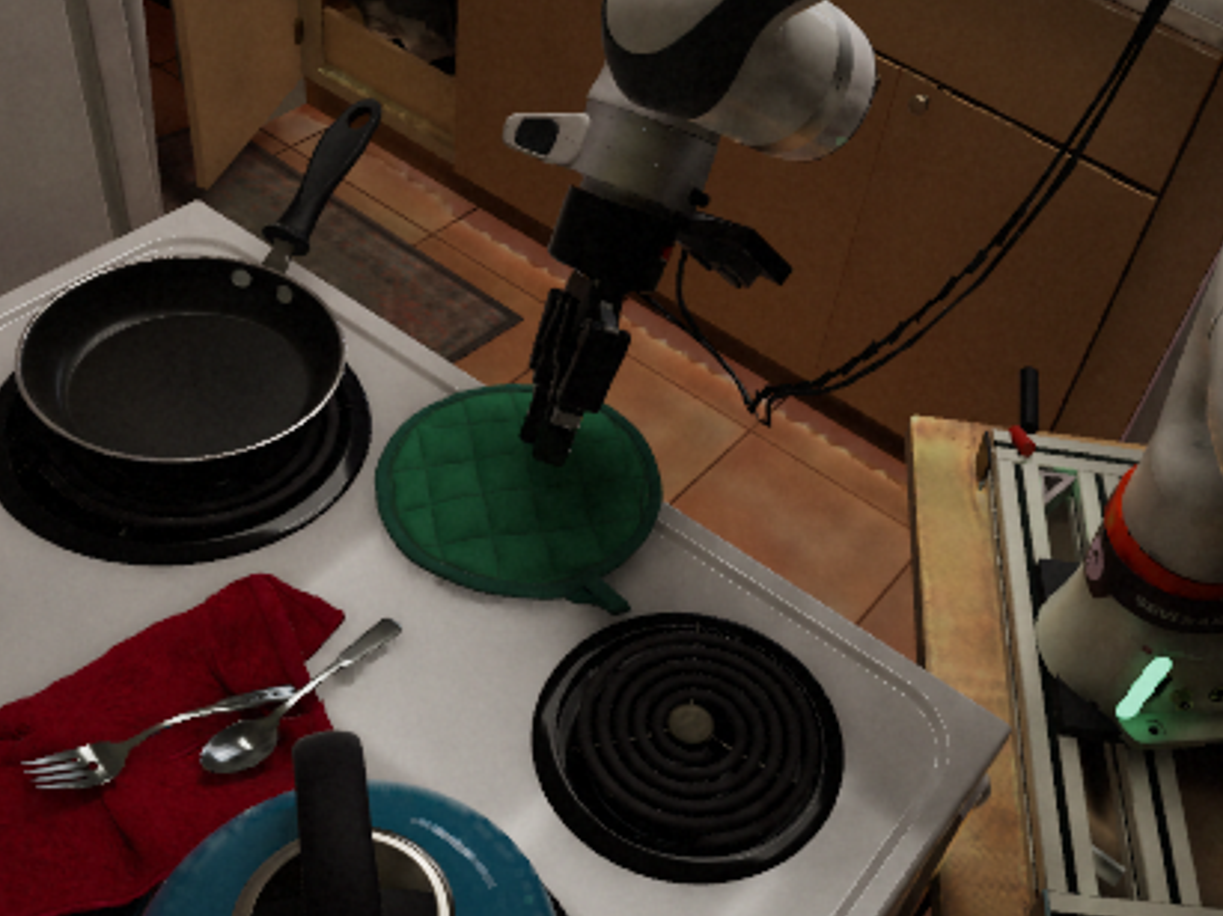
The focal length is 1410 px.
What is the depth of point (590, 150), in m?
0.864
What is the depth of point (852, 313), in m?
2.186
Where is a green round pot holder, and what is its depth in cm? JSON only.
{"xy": [429, 489], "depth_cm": 95.2}
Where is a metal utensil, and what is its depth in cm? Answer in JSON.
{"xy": [114, 756], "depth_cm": 75.8}
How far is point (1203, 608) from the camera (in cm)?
101.3
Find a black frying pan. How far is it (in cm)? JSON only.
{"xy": [183, 402], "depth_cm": 95.7}
